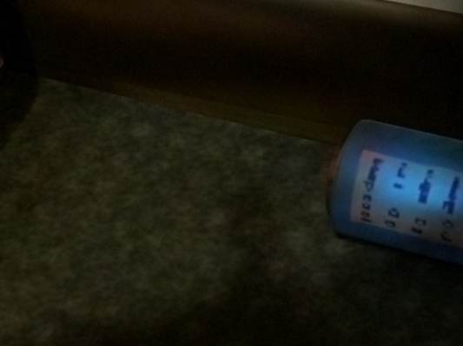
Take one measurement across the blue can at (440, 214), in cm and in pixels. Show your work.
Physical span ~ 6.4 cm
Edge pixels: (430, 256), (459, 140)
Span in pixels = sqrt((459 - 430)**2 + (256 - 140)**2) = 120 px
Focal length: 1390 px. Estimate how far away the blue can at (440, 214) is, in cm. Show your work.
Depth = focal length * physical span / span in pixels = 1390 * 6.4 / 120 = 74.1 cm
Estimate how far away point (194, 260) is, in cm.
78.2
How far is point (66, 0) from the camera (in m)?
0.85
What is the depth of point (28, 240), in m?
0.80
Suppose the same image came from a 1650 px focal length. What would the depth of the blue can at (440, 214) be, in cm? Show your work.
Depth = focal length * physical span / span in pixels = 1650 * 6.4 / 120 = 88.0 cm
